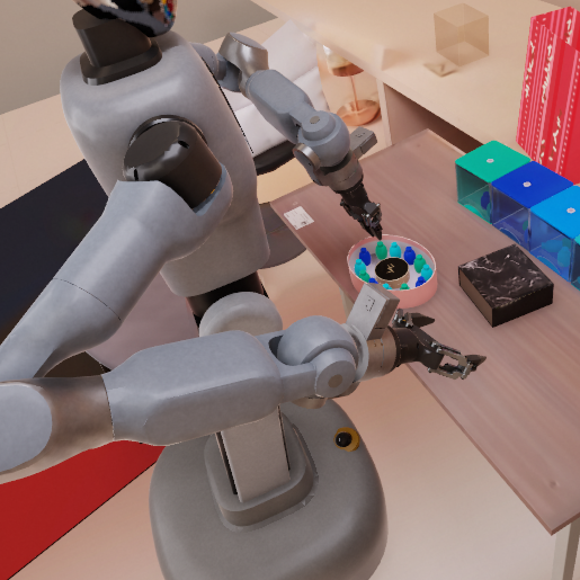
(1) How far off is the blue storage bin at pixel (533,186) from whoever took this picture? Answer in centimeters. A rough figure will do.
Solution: 130cm
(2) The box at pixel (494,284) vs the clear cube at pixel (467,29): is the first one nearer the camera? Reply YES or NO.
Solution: YES
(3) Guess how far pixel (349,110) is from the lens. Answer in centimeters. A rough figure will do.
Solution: 292cm
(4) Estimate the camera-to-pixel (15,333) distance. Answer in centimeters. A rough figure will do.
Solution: 65cm
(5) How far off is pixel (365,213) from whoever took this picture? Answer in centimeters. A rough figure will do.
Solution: 127cm
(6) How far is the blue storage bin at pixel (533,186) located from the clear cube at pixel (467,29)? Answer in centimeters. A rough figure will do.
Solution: 70cm
